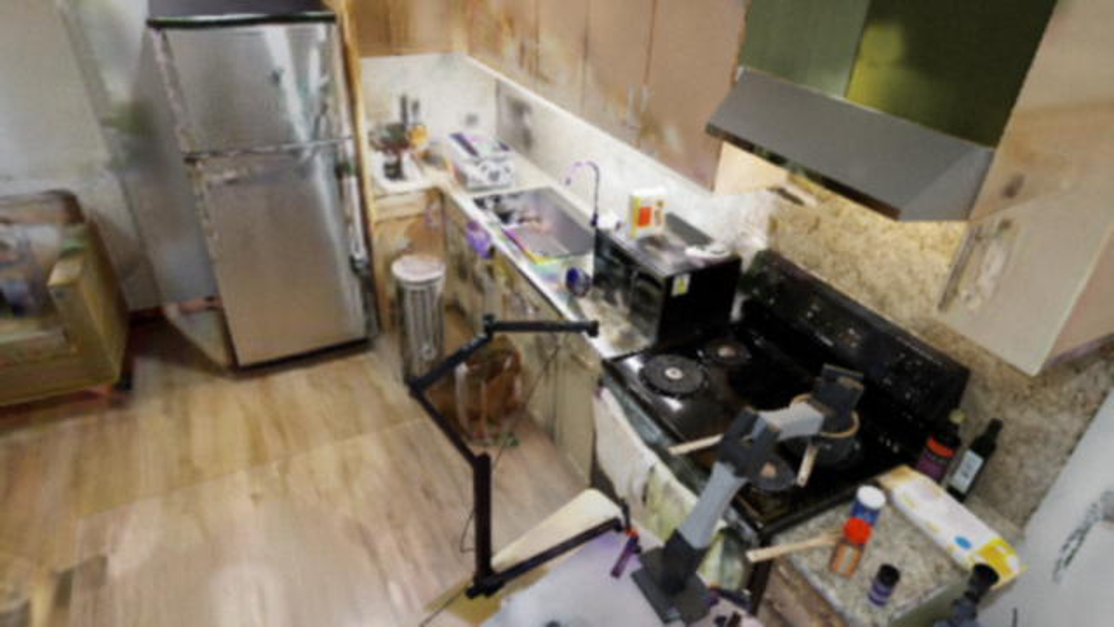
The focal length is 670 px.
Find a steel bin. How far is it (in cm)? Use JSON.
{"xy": [429, 281], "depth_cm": 306.0}
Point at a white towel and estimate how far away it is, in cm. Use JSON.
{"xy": [629, 479], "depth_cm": 202.8}
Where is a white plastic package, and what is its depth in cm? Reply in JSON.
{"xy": [928, 507], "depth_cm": 171.5}
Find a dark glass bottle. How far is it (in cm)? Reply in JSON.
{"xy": [970, 479], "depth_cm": 175.5}
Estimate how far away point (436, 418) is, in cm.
150.1
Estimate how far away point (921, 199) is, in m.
1.352
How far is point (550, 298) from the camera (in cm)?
262.1
